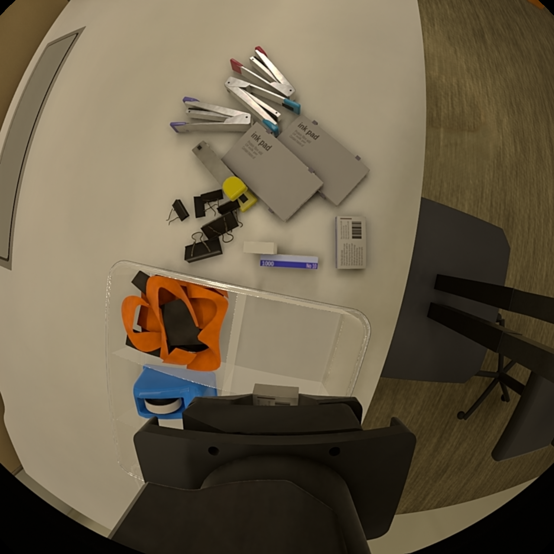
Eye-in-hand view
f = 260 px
Relative to where the jaws point in the wrist view, the black binder clip at pixel (193, 254) is 4.6 inches up.
The left-right offset of the blue tipped stapler at pixel (234, 84) with respect to the end effector is 1.8 inches to the left.
Measured along the approach axis, the fingertips are short of the stapler at pixel (272, 74) by 2.0 inches.
The lateral correction needed for the staple pack at pixel (345, 247) is to the right.
The black binder clip at pixel (193, 254) lies to the gripper's left.
To aim the arm at the stapler at pixel (272, 74), jog it 0.1 inches to the left and 12.5 inches up.
